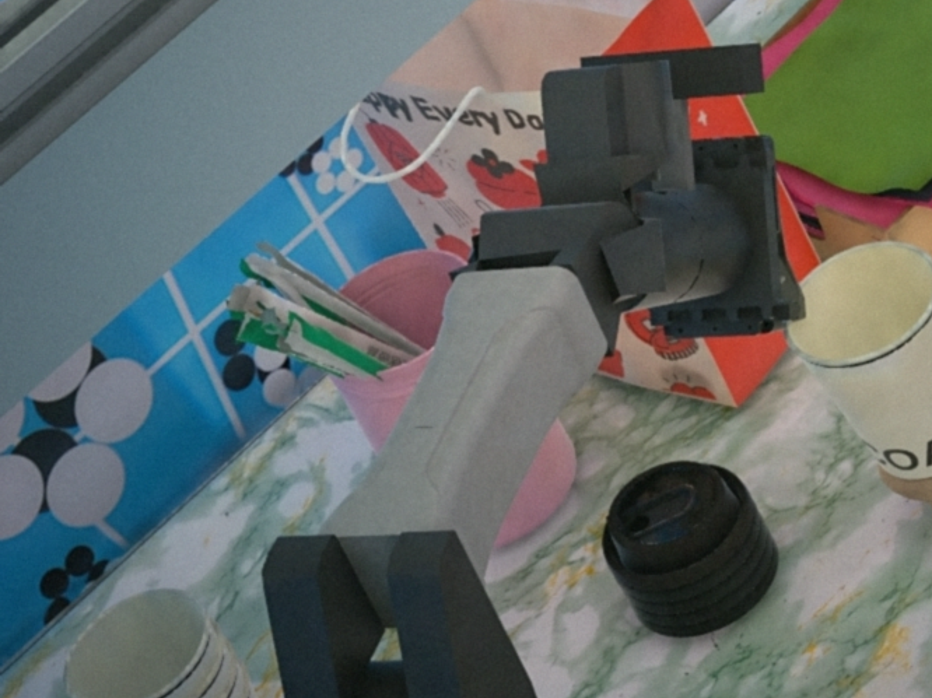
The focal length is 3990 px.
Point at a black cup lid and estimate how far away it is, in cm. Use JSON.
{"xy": [707, 509], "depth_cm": 225.4}
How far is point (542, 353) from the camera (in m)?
1.820
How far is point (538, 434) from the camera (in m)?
1.816
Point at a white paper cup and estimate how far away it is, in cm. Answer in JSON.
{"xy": [894, 305], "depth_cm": 214.2}
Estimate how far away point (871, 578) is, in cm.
225.9
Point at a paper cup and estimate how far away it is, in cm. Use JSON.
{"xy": [142, 638], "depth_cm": 224.1}
